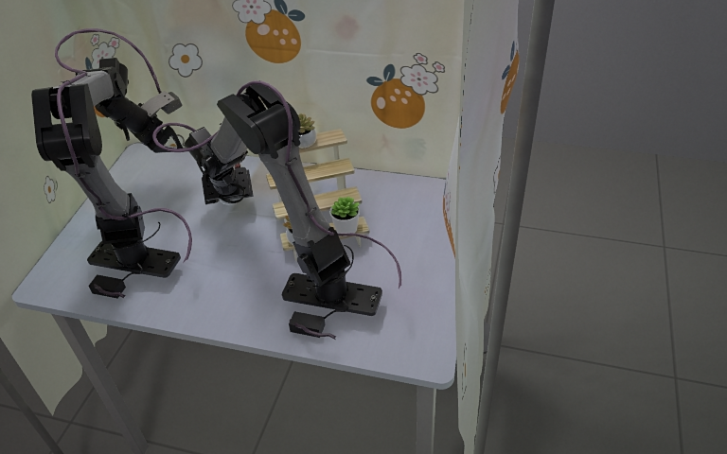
the spot at pixel x=561, y=73 depth (from camera)	2.74 metres
distance from the spot at pixel x=645, y=264 to the green succulent at x=349, y=214	1.46 metres
lens-to-green succulent at x=349, y=214 distance	1.42 metres
the spot at pixel x=505, y=450 camera distance	1.89 metres
depth reading for the spot at pixel x=645, y=264	2.40 metres
